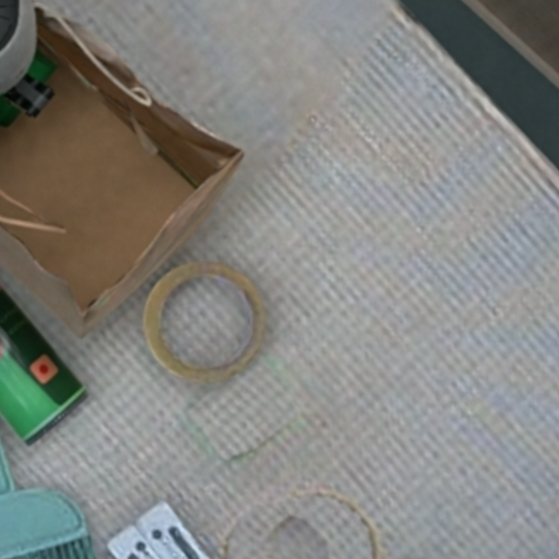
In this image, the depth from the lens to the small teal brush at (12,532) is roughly 2.10 metres.
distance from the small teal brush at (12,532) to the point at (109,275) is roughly 0.23 metres
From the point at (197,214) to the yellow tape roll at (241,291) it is 0.17 metres.
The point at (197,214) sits 1.93 metres from the camera.
